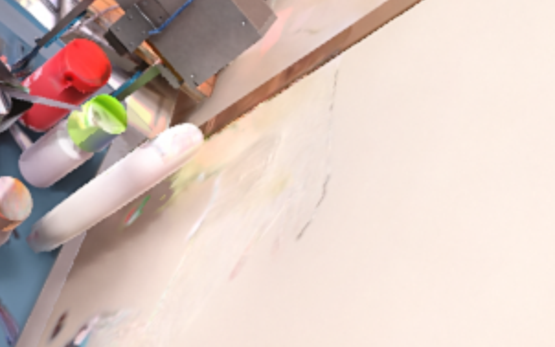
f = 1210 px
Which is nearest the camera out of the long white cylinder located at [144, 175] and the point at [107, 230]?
the long white cylinder located at [144, 175]
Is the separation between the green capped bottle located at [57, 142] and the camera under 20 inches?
nope
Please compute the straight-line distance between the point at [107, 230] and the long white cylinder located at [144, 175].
6.9 inches
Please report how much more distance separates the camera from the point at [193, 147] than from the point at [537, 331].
14.9 inches
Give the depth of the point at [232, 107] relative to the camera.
40.5 inches
